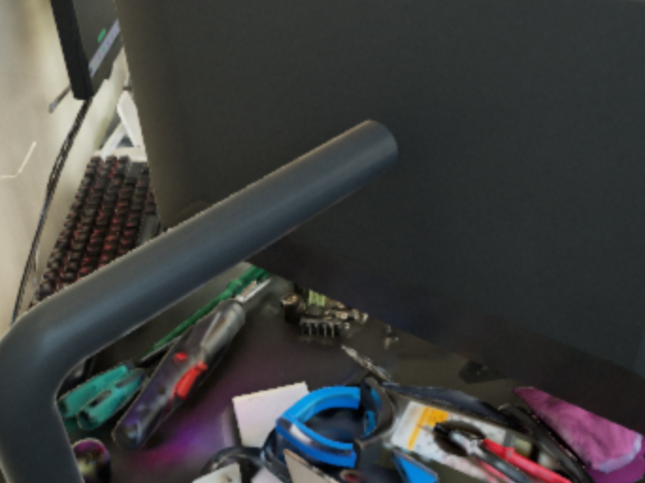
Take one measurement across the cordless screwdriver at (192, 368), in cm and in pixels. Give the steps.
Actual size ≈ 4.5 cm
Opposite edges: (169, 350), (206, 378)
Size in pixels = √((206 - 169)² + (378 - 350)²) = 46 px
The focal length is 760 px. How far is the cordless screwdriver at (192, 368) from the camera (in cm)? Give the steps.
Distance = focal length × actual size / size in pixels = 760 × 4.5 / 46 = 74.3 cm
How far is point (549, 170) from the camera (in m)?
0.378
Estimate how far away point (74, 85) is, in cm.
75.5
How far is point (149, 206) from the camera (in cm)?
98.2
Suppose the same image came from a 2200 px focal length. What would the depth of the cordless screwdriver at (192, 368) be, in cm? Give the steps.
Distance = focal length × actual size / size in pixels = 2200 × 4.5 / 46 = 215.2 cm
